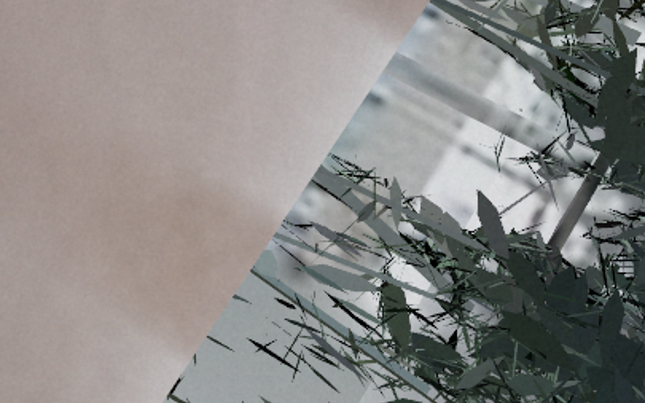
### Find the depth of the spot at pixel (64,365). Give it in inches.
25.6

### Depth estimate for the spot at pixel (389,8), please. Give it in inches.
39.0

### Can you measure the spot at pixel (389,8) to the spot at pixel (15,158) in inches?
23.7

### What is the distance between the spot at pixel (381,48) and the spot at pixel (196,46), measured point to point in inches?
20.2

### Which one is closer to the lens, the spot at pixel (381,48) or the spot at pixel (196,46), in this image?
spot at pixel (196,46)

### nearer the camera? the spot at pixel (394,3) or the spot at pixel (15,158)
spot at pixel (15,158)

